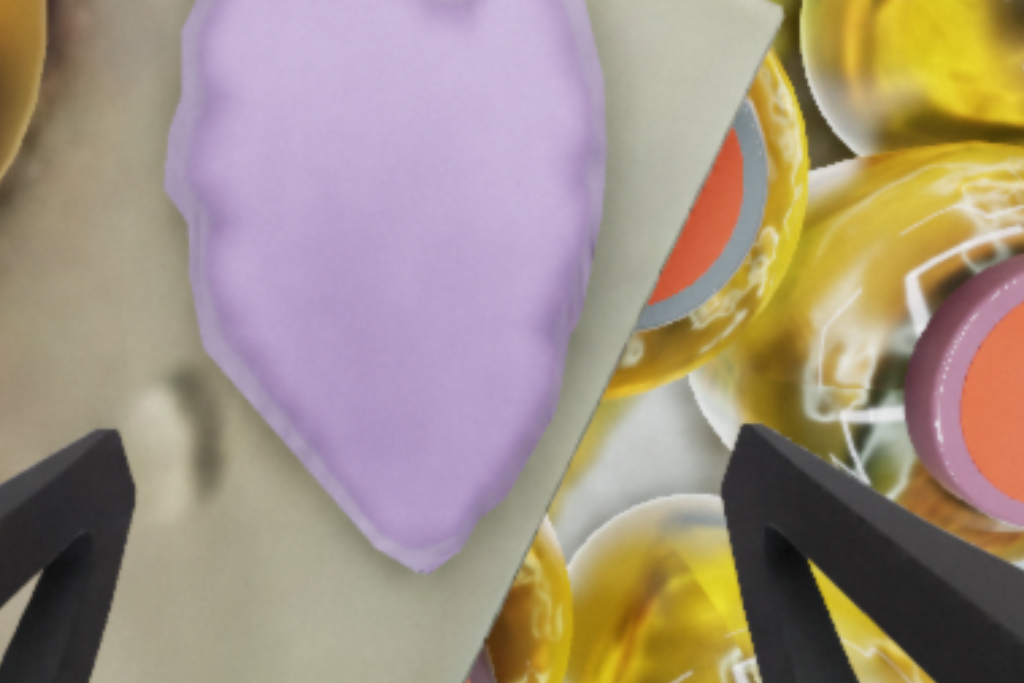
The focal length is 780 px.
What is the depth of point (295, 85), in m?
0.14
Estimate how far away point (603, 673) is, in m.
0.25
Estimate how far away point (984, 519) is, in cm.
21.4
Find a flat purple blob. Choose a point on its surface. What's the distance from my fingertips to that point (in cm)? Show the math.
Where the fingertips would meet: at (429, 458), depth ≈ 11.5 cm
Flat purple blob: at (314, 176), depth ≈ 14.7 cm
Ahead = object depth - fingertip depth = 14.7 - 11.5 = 3.2 cm
Right of the fingertips ≈ -2.2 cm
Down from the fingertips ≈ -4.9 cm
Straight-line distance = √(ahead² + right² + down²) = √(3.2² + (-2.2)² + (-4.9)²) = 6.3 cm
